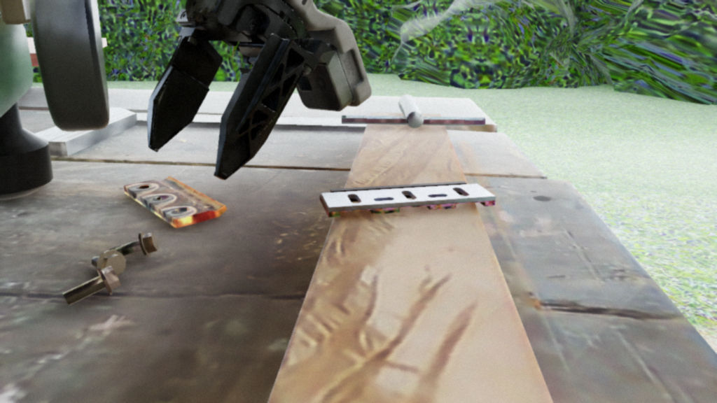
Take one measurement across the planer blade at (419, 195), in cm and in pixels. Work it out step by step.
Real span ≈ 7.7 cm
Edges: (322, 203), (489, 191)
Span in pixels = √((489 − 322)² + (203 − 191)²) = 167 px
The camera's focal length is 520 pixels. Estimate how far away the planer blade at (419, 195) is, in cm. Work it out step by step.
Depth = focal length × real span / span in pixels = 520 × 7.7 / 167 = 24.0 cm
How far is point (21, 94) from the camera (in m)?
0.276
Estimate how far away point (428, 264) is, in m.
0.180
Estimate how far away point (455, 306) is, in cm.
15.4
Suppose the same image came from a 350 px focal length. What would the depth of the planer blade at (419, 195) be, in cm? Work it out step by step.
Depth = focal length × real span / span in pixels = 350 × 7.7 / 167 = 16.1 cm
